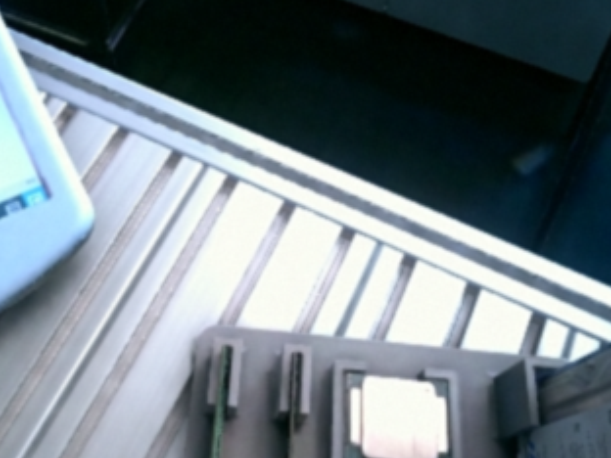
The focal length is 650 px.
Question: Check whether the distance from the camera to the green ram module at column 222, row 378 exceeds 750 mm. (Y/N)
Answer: N

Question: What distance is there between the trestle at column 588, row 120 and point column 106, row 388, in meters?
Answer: Best guess: 0.98 m.

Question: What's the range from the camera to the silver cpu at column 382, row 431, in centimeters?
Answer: Roughly 33 cm from the viewpoint.

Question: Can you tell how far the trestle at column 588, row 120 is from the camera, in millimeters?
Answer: I'd estimate 1117 mm.

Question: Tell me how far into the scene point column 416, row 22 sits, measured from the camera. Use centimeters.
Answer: Close to 157 cm.

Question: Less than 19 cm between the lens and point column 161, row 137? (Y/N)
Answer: N

